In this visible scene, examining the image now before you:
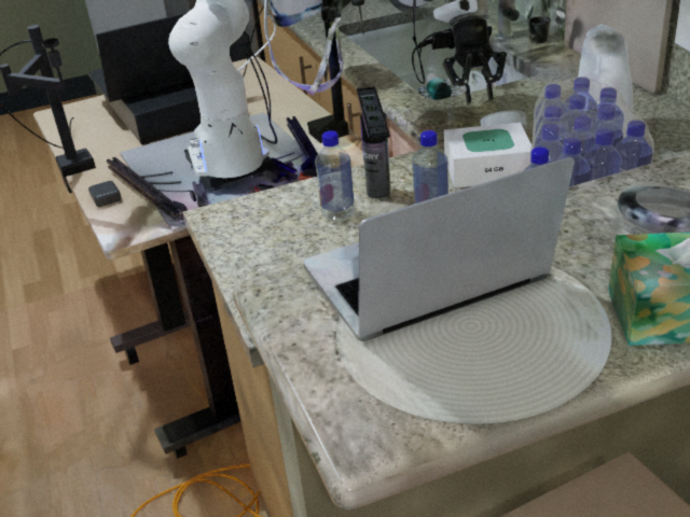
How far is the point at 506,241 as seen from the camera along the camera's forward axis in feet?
3.979

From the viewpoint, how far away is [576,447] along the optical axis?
1680 mm

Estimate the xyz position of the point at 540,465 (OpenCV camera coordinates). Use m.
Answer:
(0.371, 0.393, 1.667)

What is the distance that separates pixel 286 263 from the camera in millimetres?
1618

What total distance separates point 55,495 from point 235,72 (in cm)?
122.9

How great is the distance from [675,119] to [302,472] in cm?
117.0

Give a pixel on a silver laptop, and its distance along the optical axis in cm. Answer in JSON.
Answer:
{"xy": [486, 256], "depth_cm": 121.6}

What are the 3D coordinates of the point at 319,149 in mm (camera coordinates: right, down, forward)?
(-65, -280, 2253)

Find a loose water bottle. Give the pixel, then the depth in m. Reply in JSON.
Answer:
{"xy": [423, 163], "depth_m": 1.615}

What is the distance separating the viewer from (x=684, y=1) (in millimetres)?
1928

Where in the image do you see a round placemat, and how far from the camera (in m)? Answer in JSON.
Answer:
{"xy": [486, 366], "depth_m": 1.159}

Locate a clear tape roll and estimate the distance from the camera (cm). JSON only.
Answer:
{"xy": [492, 121], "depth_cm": 188.0}

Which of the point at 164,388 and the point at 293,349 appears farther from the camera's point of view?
the point at 164,388

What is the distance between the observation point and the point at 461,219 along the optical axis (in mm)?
1142

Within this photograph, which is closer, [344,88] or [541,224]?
[541,224]

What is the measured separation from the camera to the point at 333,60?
86.89 inches

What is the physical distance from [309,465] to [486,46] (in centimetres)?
100.2

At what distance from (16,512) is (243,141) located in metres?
1.152

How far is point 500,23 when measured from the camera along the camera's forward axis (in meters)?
2.441

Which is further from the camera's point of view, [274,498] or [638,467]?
[274,498]

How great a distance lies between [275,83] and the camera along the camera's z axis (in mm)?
2638
